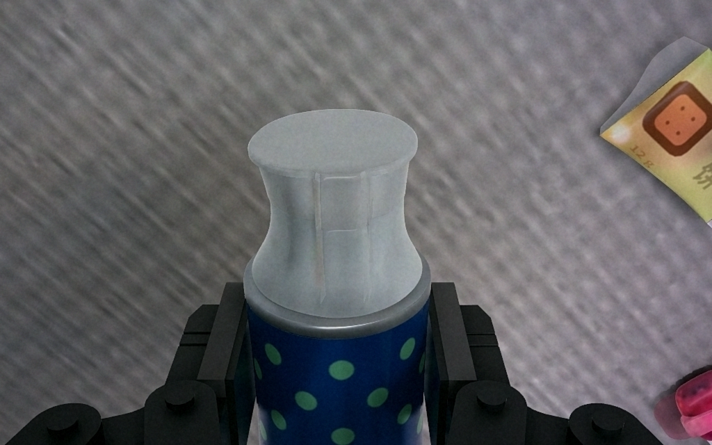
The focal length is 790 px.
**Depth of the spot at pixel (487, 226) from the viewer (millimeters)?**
290 millimeters

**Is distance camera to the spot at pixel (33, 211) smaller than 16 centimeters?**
no

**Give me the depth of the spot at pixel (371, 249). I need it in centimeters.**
14.0 centimeters

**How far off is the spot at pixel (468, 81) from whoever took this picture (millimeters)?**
266 millimeters

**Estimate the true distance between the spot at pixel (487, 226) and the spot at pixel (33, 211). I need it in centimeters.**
16.5 centimeters

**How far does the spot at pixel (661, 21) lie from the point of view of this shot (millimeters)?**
257 millimeters

